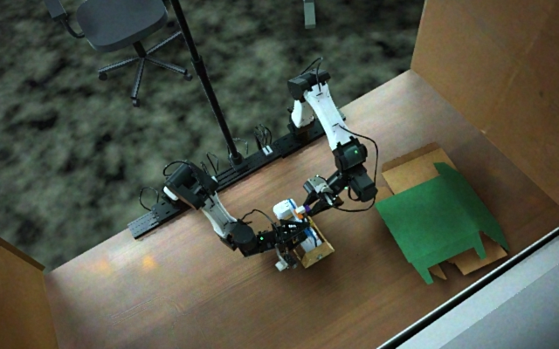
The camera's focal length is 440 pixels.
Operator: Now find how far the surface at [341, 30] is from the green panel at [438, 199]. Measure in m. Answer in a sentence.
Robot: It's about 1.85 m.
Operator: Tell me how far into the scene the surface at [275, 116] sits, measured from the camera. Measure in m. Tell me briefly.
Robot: Roughly 2.65 m.
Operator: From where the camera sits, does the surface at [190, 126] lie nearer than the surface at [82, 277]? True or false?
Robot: False
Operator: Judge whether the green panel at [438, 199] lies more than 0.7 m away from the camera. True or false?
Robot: True
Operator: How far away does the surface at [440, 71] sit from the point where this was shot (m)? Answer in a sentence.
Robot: It's roughly 1.61 m from the lens.
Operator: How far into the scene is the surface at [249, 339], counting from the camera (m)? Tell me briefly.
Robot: About 1.33 m.
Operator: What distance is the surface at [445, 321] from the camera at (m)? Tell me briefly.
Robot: Depth: 0.95 m.
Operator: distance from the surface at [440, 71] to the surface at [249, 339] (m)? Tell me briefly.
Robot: Close to 1.15 m.
